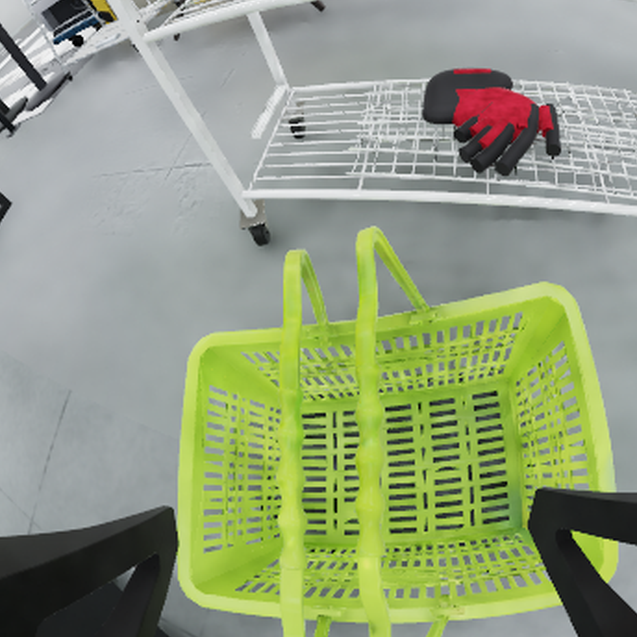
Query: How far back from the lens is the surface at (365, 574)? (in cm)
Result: 13 cm
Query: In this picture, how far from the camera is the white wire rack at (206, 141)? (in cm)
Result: 43 cm
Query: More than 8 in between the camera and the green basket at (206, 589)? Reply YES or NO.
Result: YES
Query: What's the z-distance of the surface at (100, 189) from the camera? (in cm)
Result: 84 cm
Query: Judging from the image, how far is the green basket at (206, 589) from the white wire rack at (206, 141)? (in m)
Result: 0.48 m
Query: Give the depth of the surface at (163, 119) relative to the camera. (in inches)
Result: 35 in
